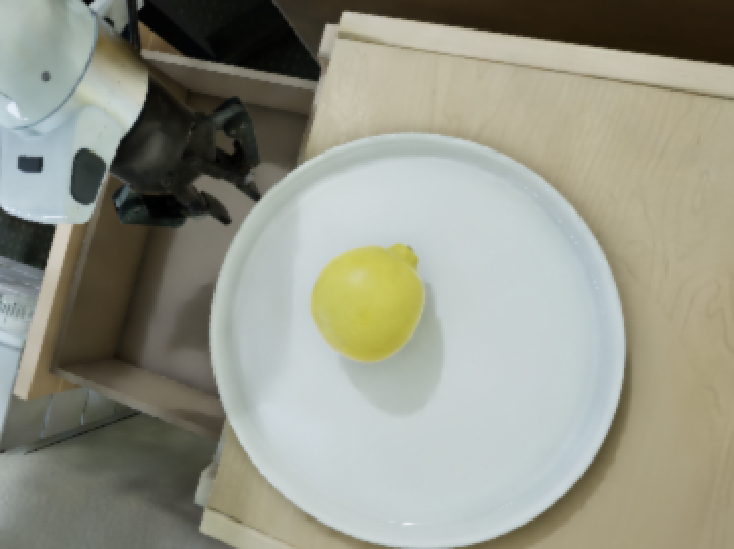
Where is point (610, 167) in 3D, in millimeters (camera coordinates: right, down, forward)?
(149, -66, 376)

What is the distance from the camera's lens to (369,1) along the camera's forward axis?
573mm

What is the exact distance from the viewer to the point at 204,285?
62.0cm

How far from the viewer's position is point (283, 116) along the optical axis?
0.610 m

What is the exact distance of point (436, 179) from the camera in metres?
0.391

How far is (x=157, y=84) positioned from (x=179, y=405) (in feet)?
1.023

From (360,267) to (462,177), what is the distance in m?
0.099

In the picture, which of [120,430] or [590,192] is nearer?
[590,192]

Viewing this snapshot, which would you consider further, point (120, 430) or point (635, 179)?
point (120, 430)

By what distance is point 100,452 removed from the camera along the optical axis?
0.700m

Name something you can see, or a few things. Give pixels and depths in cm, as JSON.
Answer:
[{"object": "yellow lemon", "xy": [383, 306], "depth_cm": 33.6}, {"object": "white plate", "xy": [423, 478], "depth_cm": 38.7}]

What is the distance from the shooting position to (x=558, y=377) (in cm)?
37.2

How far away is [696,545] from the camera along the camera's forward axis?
362 mm

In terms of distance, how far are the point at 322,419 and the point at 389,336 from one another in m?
0.099

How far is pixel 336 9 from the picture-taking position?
0.611 meters

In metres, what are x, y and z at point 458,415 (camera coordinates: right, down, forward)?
(0.057, 0.090, 0.384)

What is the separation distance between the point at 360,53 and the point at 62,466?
0.557 m

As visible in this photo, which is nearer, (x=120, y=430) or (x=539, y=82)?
(x=539, y=82)
